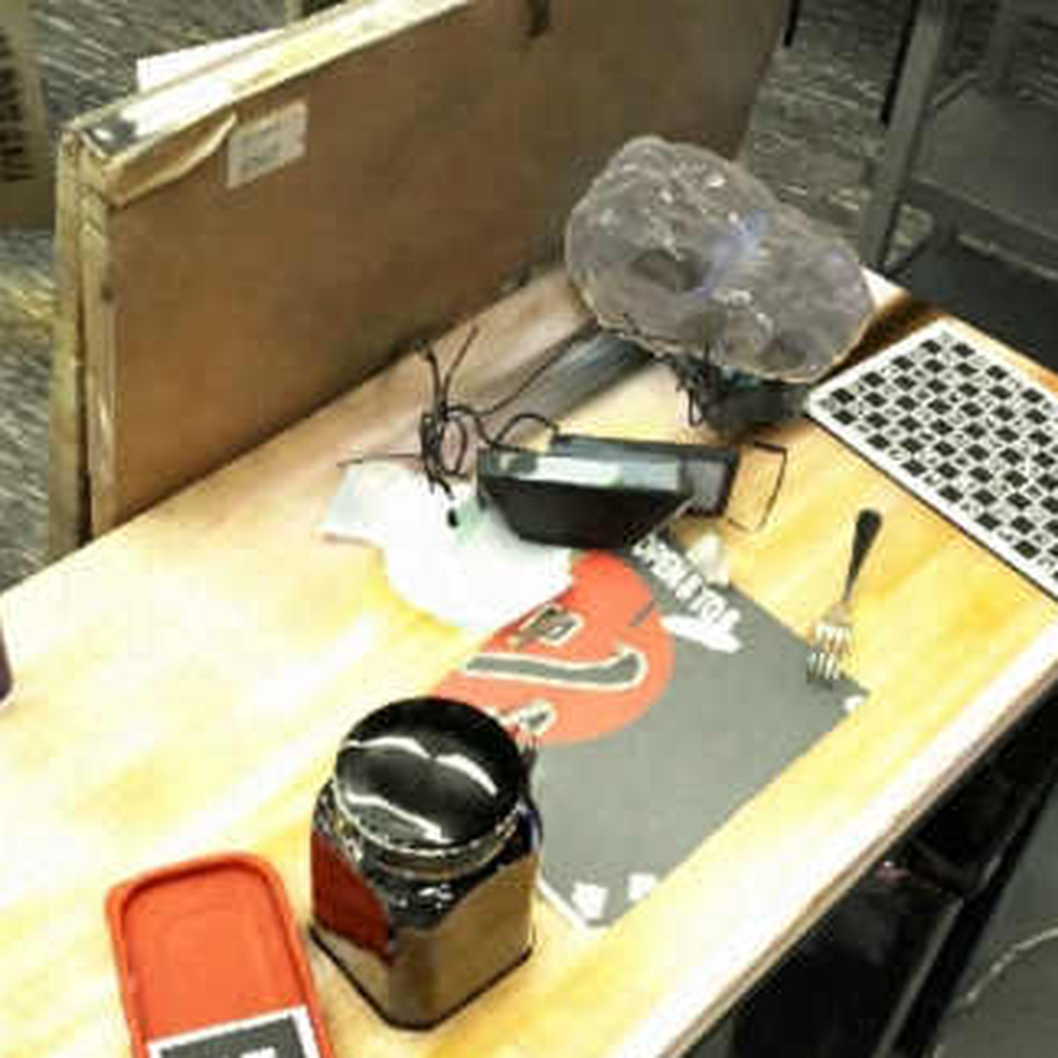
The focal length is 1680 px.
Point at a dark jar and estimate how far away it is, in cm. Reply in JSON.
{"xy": [386, 906], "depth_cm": 95.0}
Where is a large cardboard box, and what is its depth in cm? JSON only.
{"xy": [468, 151], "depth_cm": 134.7}
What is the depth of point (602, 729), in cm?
120.0
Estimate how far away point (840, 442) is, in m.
1.430
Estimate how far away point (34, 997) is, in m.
1.041
